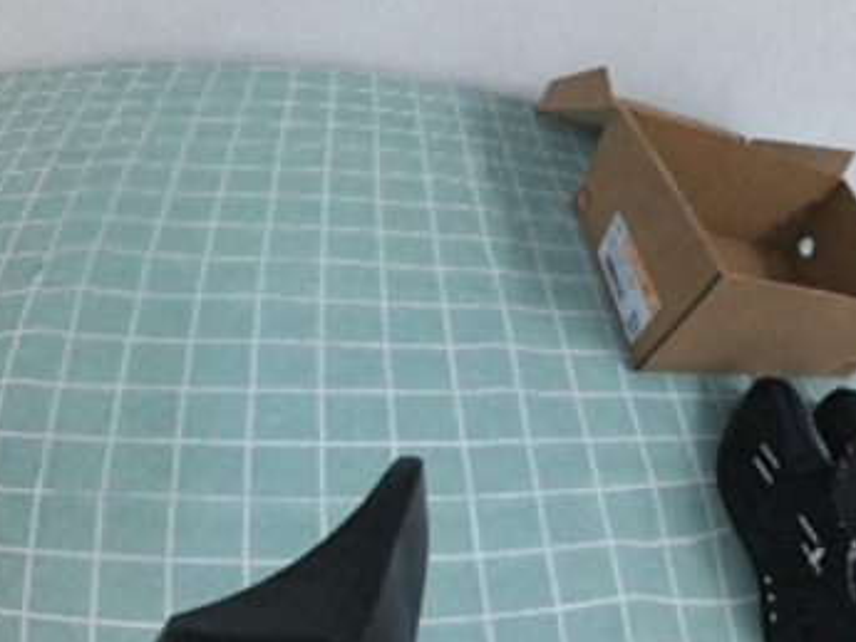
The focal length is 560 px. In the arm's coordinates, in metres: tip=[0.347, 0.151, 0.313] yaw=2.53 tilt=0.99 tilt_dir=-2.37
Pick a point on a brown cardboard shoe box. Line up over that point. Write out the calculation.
Brown cardboard shoe box: pixel (661, 226)
Spot straight below the gripper: (437, 627)
Error right in the picture ≈ 0.152 m
Error up in the picture ≈ 0.274 m
Picture right, in the arm's axes = (cos(yaw), sin(yaw)) = (cos(2.53), sin(2.53)) = (-0.819, 0.574)
Picture up, in the arm's axes = (-sin(yaw), cos(yaw)) = (-0.574, -0.819)
Move = error right × picture right + error up × picture up = 0.152 × (-0.819, 0.574) + 0.274 × (-0.574, -0.819) = (-0.282, -0.137) m
Goal = tip + move = (0.347, 0.151) + (-0.282, -0.137) = (0.065, 0.014) m
Length of the move = √((-0.282)² + (-0.137)²) = 0.314 m
Lined up already (within 0.02 m)? 0.314 ≥ 0.02, so no
